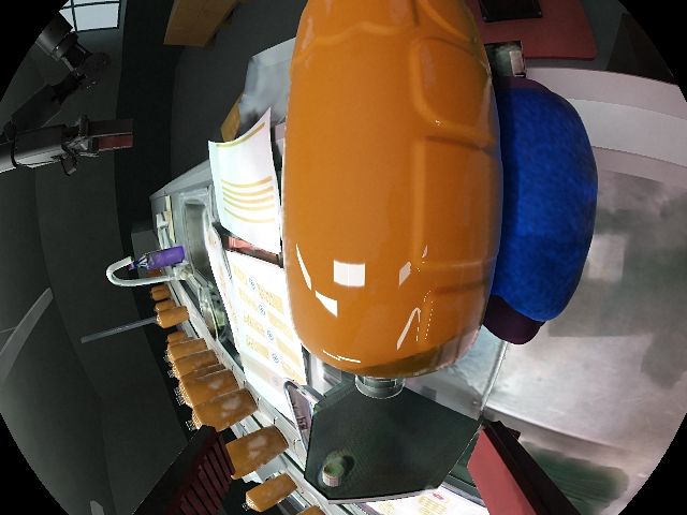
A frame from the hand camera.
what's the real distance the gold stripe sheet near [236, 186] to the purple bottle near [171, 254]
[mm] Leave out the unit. 713
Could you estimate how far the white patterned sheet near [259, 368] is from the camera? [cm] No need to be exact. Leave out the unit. 45
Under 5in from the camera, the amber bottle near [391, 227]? yes
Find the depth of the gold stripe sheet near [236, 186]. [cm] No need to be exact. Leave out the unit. 37
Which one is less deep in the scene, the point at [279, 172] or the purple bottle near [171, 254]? point at [279, 172]
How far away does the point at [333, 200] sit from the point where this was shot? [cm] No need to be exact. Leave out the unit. 7
